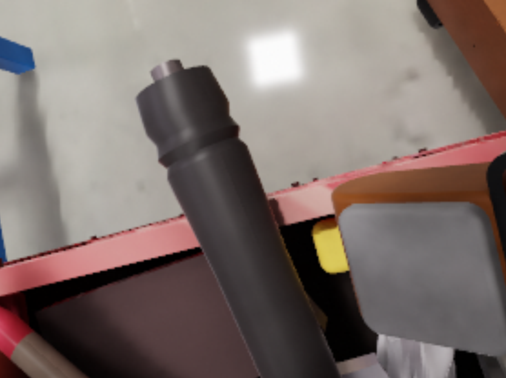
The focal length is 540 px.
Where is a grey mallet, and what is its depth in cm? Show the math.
Position in the image: (182, 97)
Edges: (245, 345), (314, 316)
Span in pixels = √((314 − 245)² + (345 − 316)²) = 75 px
Physical span ≈ 2.0 cm
Depth = focal length × physical span / span in pixels = 540 × 2.0 / 75 = 14.4 cm
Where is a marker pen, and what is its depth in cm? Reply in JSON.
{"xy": [55, 371], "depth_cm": 17.4}
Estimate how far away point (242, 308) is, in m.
0.139
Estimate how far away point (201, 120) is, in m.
0.144
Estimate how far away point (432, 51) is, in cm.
80.8
